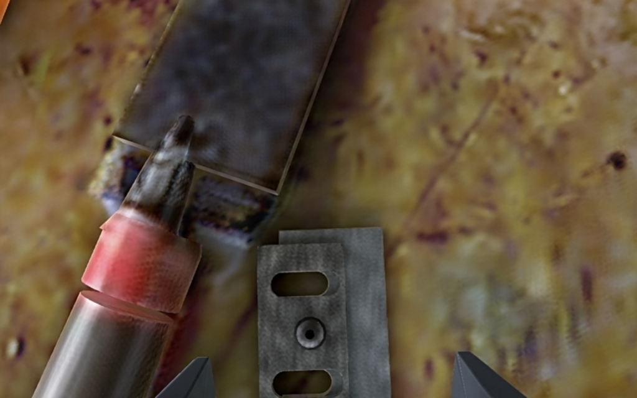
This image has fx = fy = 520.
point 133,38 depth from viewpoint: 15.7 centimeters.
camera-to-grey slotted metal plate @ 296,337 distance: 13.8 centimeters.
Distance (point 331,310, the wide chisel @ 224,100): 6.3 centimeters.
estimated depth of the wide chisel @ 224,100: 13.8 centimeters.
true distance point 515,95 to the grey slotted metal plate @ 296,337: 9.4 centimeters.
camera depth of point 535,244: 14.6 centimeters.
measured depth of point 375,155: 15.1 centimeters.
